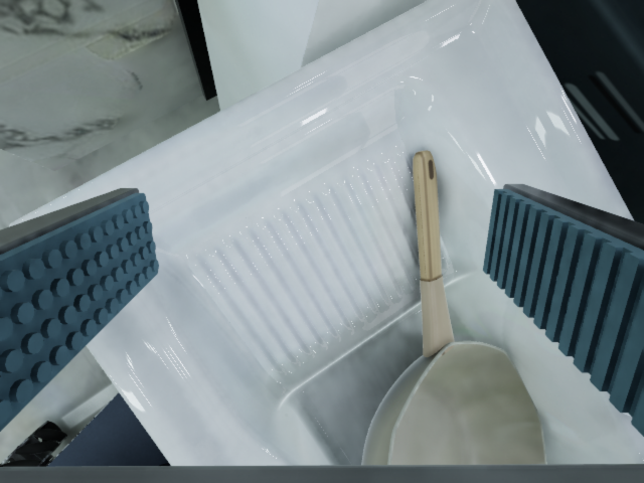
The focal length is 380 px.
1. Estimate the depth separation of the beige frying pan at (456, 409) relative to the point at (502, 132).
Approx. 158 mm.
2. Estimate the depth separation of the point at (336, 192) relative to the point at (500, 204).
Approx. 293 mm.
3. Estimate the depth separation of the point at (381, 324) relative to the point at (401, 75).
Approx. 90 mm.
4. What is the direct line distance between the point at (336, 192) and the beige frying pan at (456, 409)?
Approx. 361 mm.
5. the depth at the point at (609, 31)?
Approx. 401 mm.
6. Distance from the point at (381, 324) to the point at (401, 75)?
Approx. 268 mm.
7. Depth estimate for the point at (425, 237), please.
Approx. 398 mm.
